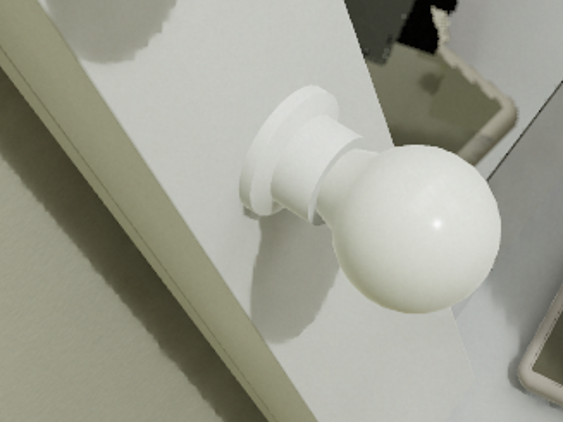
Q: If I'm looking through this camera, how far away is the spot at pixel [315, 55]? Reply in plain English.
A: The distance from the camera to the spot at pixel [315, 55] is 591 mm.
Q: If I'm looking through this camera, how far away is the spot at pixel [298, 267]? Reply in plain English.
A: The distance from the camera to the spot at pixel [298, 267] is 674 mm.
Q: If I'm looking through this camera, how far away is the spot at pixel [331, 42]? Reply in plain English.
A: The distance from the camera to the spot at pixel [331, 42] is 596 mm.
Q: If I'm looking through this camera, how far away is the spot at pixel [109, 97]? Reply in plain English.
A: The distance from the camera to the spot at pixel [109, 97] is 499 mm.
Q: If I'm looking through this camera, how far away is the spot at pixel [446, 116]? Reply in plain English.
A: The distance from the camera to the spot at pixel [446, 116] is 811 mm.
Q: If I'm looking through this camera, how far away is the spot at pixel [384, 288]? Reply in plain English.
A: The distance from the camera to the spot at pixel [384, 288] is 569 mm.
